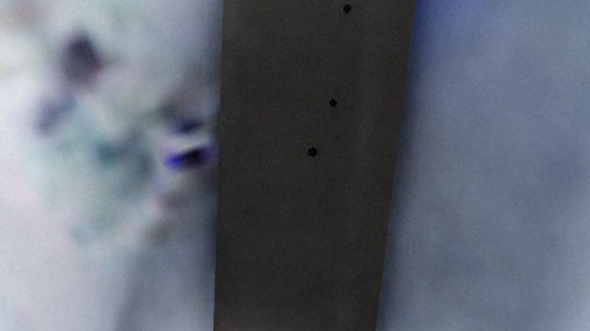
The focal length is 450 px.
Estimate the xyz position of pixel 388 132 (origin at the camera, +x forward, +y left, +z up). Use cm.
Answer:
(8.3, -1.7, 0.6)

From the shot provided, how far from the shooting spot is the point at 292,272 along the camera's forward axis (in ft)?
0.290

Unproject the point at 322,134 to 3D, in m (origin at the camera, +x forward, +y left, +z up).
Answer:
(0.082, -0.005, 0.006)

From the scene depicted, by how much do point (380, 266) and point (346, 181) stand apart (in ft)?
0.060

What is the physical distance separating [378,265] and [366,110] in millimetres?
30

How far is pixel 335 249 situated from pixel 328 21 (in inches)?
1.66

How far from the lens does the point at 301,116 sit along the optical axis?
81 mm

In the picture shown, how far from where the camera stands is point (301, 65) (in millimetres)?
79

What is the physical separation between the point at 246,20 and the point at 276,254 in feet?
0.144

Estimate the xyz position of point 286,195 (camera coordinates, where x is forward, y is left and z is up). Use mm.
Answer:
(84, 2, -6)

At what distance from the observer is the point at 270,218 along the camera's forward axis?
0.085 meters

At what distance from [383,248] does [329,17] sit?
0.044 meters

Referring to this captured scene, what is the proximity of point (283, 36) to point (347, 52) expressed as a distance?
11 mm

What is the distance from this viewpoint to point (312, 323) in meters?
0.091

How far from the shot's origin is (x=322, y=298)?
9.0 cm

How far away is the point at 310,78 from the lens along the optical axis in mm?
79

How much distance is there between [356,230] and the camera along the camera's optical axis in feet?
0.285

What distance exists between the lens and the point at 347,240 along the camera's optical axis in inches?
3.44
